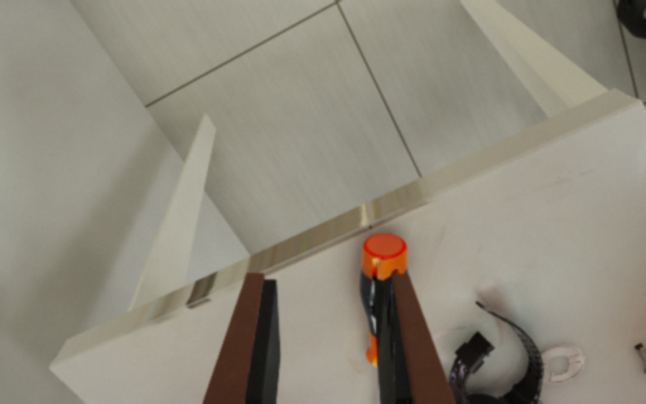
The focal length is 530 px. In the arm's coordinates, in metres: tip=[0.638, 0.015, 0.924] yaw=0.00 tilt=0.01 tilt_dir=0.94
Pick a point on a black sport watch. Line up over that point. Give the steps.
Black sport watch: at (472, 360)
Going straight down, the gripper lands: above the image
Offset right in the image ≈ 0.108 m
Offset up in the image ≈ -0.200 m
Image right, in the arm's axes = (cos(yaw), sin(yaw)) = (cos(0.00), sin(0.00)) = (1.000, 0.000)
Image up, in the arm's axes = (-sin(yaw), cos(yaw)) = (0.000, 1.000)
Move = offset right × image right + offset up × image up = 0.108 × (1.000, 0.000) + (-0.200) × (0.000, 1.000) = (0.108, -0.200) m
Target = tip + move = (0.638, 0.015) + (0.108, -0.200) = (0.746, -0.185) m
Length of the move = √(0.108² + (-0.200)²) = 0.227 m
Already lined up (within 0.02 m)? 0.227 ≥ 0.02, so no
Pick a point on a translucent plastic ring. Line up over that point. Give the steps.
Translucent plastic ring: at (578, 362)
Going straight down, the gripper lands: above the image
Offset right in the image ≈ 0.200 m
Offset up in the image ≈ -0.225 m
Image right, in the arm's axes = (cos(yaw), sin(yaw)) = (cos(0.00), sin(0.00)) = (1.000, 0.000)
Image up, in the arm's axes = (-sin(yaw), cos(yaw)) = (0.000, 1.000)
Move = offset right × image right + offset up × image up = 0.200 × (1.000, 0.000) + (-0.225) × (0.000, 1.000) = (0.200, -0.225) m
Target = tip + move = (0.638, 0.015) + (0.200, -0.225) = (0.838, -0.210) m
Length of the move = √(0.200² + (-0.225)²) = 0.301 m
Already lined up (within 0.02 m)? 0.301 ≥ 0.02, so no
